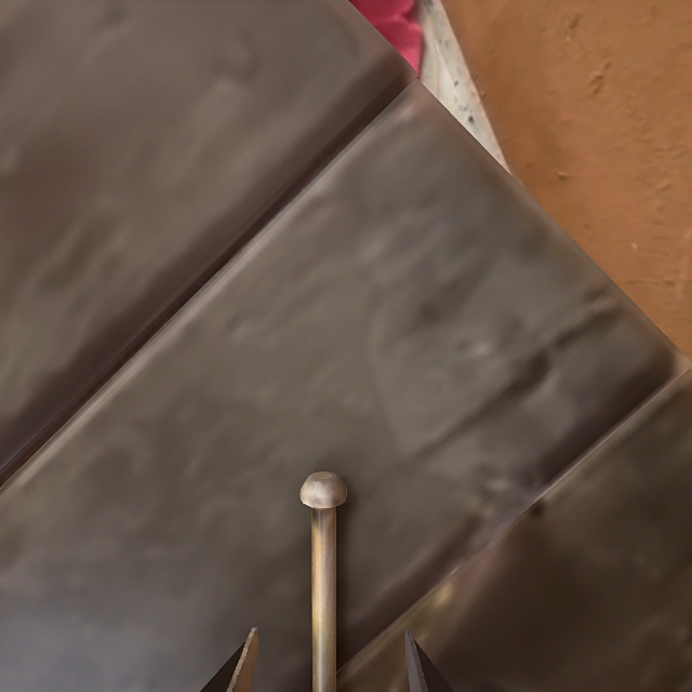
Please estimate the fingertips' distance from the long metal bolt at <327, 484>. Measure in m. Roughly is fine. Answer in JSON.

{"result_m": 0.03}

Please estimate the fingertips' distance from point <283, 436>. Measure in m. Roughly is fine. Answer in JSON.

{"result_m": 0.04}

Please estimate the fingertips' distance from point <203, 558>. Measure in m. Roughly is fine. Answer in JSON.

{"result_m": 0.03}

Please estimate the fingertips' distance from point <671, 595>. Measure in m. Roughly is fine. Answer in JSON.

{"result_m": 0.07}

